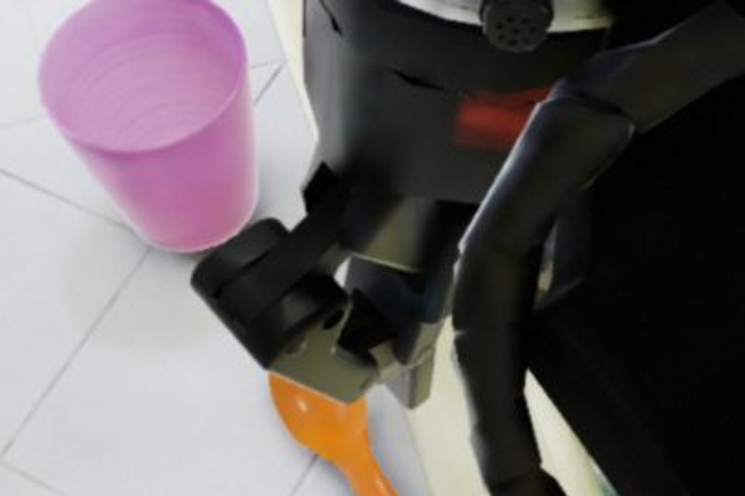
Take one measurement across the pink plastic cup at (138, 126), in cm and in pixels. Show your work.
Actual size ≈ 7.1 cm
Endpoints: (55, 126), (253, 126)
Apparent size = 253 − 55 = 198 px
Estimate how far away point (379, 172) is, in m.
0.212
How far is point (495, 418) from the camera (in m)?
0.146
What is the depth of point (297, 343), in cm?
23.2
